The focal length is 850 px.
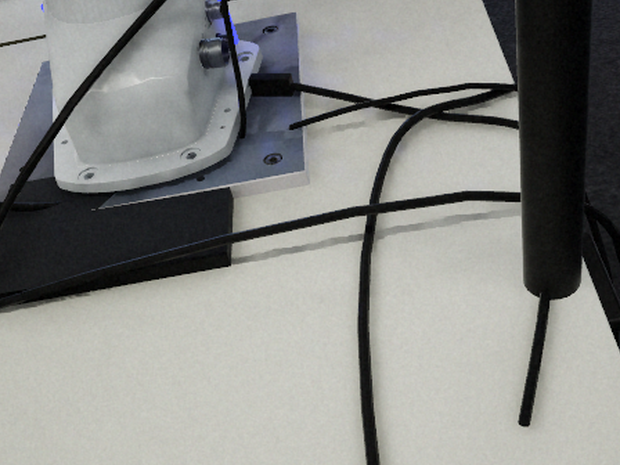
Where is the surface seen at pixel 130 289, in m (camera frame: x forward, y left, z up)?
(0.585, 0.123, -0.039)

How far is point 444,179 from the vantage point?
0.60 metres

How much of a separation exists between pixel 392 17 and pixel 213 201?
0.938 ft

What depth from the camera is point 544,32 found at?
383 millimetres

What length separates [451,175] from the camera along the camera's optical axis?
0.60 metres

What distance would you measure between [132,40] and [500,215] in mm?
294

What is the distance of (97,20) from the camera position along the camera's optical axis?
24.79 inches

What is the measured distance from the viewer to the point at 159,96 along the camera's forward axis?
0.62 metres

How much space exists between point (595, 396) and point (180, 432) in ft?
0.76

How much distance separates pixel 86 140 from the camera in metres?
0.64

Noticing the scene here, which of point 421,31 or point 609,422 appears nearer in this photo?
point 609,422

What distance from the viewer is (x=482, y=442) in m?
0.44

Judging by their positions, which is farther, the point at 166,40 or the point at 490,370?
the point at 166,40

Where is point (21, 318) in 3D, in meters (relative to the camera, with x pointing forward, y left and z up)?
(0.586, 0.197, -0.059)

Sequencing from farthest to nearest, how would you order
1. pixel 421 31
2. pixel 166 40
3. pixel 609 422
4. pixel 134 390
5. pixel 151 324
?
1. pixel 421 31
2. pixel 166 40
3. pixel 151 324
4. pixel 134 390
5. pixel 609 422

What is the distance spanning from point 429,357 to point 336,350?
0.06 meters

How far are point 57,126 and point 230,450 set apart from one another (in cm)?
26.8

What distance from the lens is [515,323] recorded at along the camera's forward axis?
0.49 meters

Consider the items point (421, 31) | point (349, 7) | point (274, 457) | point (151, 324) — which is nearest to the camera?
point (274, 457)

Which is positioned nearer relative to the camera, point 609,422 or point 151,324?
point 609,422

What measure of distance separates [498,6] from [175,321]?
190.1 centimetres

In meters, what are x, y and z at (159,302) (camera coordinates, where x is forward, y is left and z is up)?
(0.570, 0.100, -0.047)

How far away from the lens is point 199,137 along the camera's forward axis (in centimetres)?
64.9
